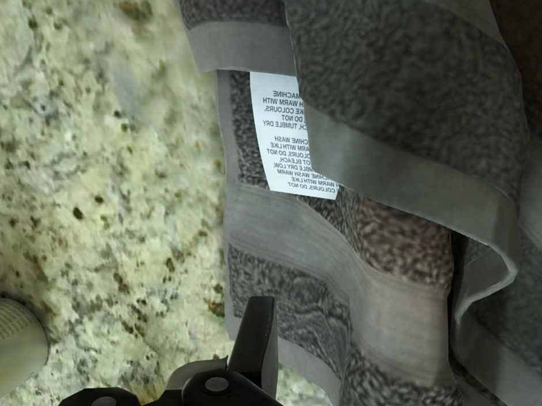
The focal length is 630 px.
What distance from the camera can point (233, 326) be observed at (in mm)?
316

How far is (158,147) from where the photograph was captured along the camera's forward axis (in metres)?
0.313

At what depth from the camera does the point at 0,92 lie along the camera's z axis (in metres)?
0.343

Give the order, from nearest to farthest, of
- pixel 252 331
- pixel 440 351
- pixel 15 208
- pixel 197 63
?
pixel 252 331
pixel 440 351
pixel 197 63
pixel 15 208

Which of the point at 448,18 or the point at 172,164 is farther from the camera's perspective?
the point at 172,164

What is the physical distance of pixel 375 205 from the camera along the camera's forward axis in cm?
20.3

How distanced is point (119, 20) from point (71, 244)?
125mm

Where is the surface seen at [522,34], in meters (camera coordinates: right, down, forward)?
(0.090, -0.060, 0.224)

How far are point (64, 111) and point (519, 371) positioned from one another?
248mm

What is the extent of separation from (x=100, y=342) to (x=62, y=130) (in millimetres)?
121

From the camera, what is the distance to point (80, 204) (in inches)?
13.46

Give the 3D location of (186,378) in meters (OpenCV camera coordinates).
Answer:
(-0.016, 0.034, 0.123)

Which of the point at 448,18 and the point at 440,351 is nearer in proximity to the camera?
the point at 448,18

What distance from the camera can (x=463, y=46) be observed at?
0.557 feet

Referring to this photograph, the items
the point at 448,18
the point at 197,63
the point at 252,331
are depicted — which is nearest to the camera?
the point at 252,331

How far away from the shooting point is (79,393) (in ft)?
0.357

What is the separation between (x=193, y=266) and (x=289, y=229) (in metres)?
0.067

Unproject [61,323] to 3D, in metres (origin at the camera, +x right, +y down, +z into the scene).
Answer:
(-0.121, 0.069, 0.371)

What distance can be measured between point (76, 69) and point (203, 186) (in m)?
0.087

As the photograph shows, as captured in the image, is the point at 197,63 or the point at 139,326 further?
the point at 139,326

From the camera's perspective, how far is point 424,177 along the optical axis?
17.7 centimetres

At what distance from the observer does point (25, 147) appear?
0.346m

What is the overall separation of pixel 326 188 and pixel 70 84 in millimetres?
155
